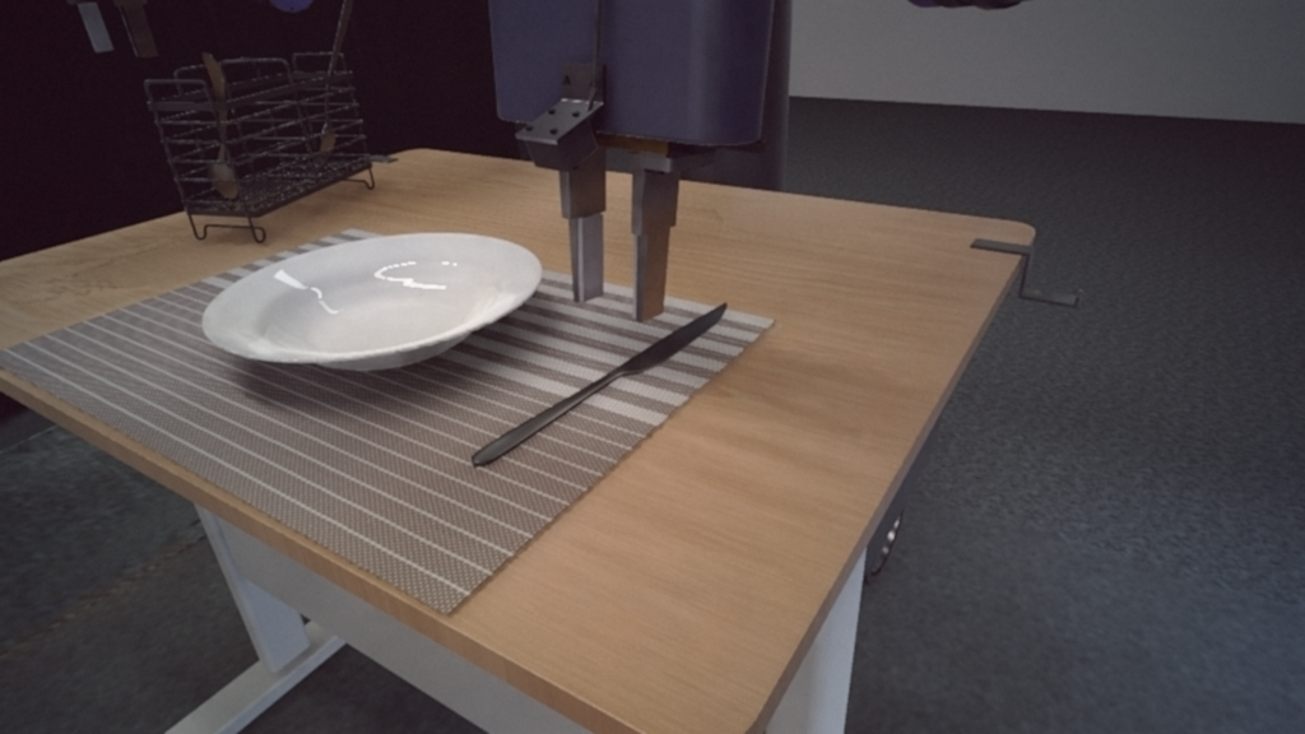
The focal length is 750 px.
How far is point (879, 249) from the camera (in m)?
0.624
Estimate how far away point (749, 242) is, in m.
0.651
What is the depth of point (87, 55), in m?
1.610
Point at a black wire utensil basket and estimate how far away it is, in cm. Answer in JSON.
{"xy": [277, 182], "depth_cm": 77.1}
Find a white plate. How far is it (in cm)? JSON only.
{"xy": [426, 279], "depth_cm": 55.8}
